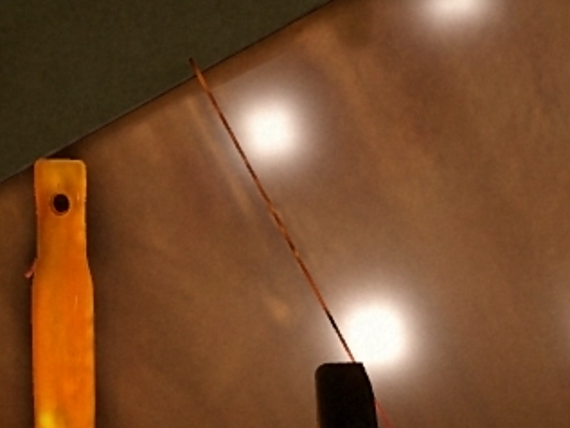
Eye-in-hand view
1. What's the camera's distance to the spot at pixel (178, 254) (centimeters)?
About 32.1 centimeters
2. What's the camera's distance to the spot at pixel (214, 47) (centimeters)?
About 107.6 centimeters
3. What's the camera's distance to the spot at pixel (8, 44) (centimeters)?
About 106.5 centimeters
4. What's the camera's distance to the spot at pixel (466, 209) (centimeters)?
About 32.3 centimeters
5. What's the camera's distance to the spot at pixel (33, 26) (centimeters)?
About 106.4 centimeters
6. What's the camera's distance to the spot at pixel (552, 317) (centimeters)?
About 33.0 centimeters
